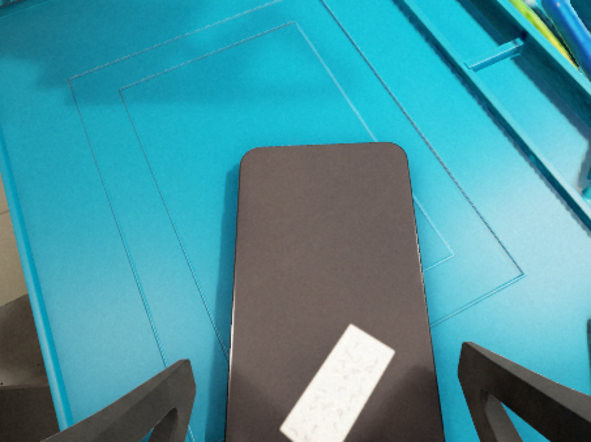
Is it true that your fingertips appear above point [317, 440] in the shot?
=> Yes.
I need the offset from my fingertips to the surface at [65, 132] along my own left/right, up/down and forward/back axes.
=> 127 mm left, 67 mm up and 95 mm forward in the gripper frame.
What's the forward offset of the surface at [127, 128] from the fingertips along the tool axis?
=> 94 mm forward.
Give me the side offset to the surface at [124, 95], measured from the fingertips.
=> Roughly 101 mm left for the surface at [124, 95].
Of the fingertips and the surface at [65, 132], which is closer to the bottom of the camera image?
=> The fingertips are nearer the bottom of the camera image than the surface at [65, 132].
